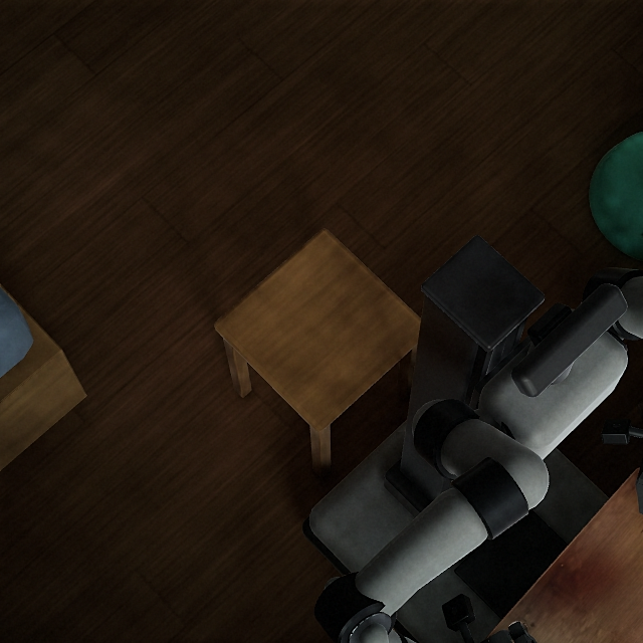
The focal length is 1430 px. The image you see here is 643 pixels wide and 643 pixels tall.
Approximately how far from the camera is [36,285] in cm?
322.5

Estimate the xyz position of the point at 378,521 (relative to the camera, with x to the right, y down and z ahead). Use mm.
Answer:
(112, 396, 2829)

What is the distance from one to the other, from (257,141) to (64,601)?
113.9cm

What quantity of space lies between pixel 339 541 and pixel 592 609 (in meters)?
0.695

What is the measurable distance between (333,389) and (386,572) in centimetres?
95.5

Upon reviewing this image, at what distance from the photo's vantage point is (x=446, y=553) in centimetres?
176.2

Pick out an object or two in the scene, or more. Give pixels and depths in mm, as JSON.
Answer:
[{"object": "wooden stool", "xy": [292, 343], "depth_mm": 2732}]

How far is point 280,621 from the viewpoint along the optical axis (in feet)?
9.684

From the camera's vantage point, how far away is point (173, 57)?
11.257 ft

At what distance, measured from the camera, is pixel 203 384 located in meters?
3.137

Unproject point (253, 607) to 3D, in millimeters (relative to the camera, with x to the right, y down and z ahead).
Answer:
(-140, 592, 2963)

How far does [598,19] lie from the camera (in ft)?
11.332

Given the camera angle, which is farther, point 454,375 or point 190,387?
point 190,387

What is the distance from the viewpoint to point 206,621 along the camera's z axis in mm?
2954

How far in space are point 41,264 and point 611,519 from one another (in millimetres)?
1518

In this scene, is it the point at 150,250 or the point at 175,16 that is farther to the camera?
the point at 175,16

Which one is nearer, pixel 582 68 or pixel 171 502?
pixel 171 502

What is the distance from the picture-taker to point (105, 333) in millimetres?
3183
